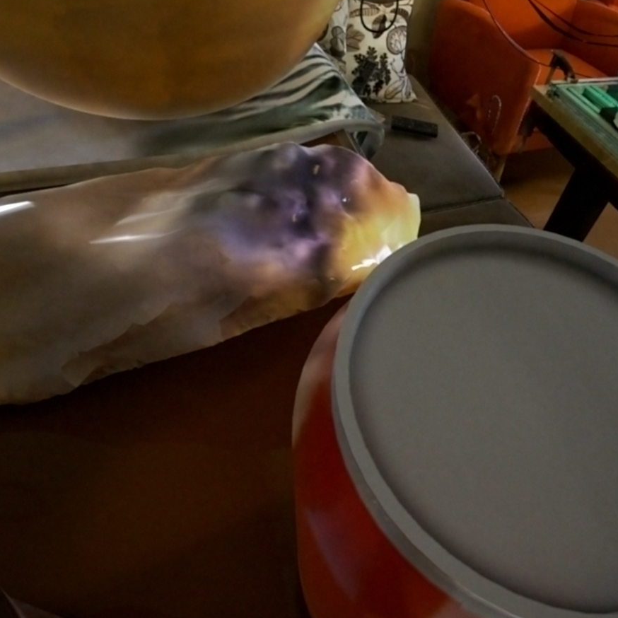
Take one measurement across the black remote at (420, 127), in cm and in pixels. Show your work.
Actual size: about 16.2 cm
Edge pixels: (391, 122), (438, 131)
Size in pixels = sqrt((438 - 391)^2 + (131 - 122)^2) = 48 px
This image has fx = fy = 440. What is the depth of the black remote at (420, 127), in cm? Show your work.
Depth = focal length * actual size / size in pixels = 440 * 16.2 / 48 = 148.5 cm
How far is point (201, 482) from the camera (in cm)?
15.6
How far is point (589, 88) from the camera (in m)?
1.124
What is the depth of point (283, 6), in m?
0.209
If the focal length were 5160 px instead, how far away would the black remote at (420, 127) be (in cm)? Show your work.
Depth = focal length * actual size / size in pixels = 5160 * 16.2 / 48 = 1741.5 cm
